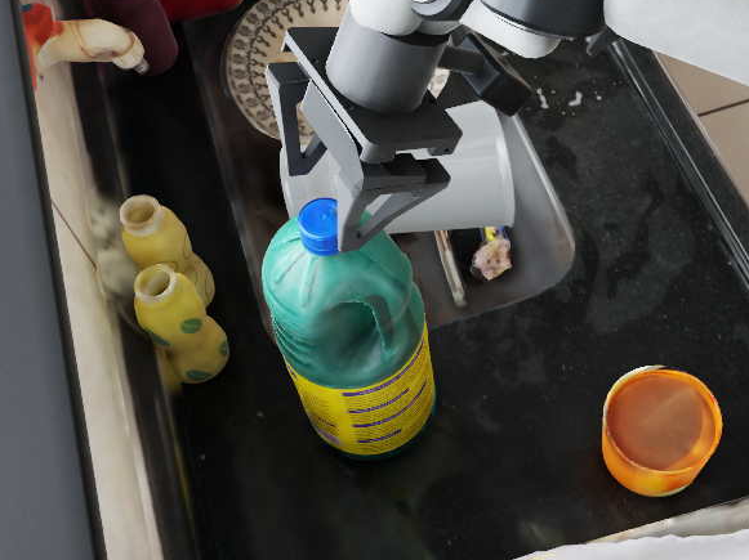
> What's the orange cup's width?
The estimated width of the orange cup is 3.7 inches.
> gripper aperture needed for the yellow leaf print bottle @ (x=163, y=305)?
From the image, the width of the yellow leaf print bottle @ (x=163, y=305) is estimated at 1.9 inches.
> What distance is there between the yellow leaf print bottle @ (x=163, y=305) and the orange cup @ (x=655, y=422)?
As the crow flies, the yellow leaf print bottle @ (x=163, y=305) to the orange cup @ (x=655, y=422) is 15.8 inches.
